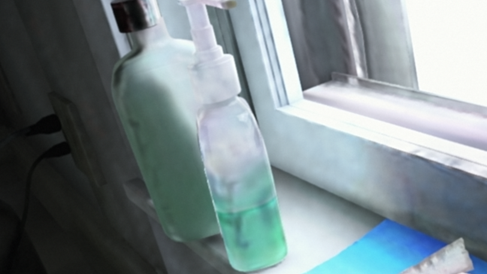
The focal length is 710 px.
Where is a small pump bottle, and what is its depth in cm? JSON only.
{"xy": [253, 222], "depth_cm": 44.4}
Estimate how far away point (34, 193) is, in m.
1.482
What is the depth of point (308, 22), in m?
0.593
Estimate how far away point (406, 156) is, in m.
0.436
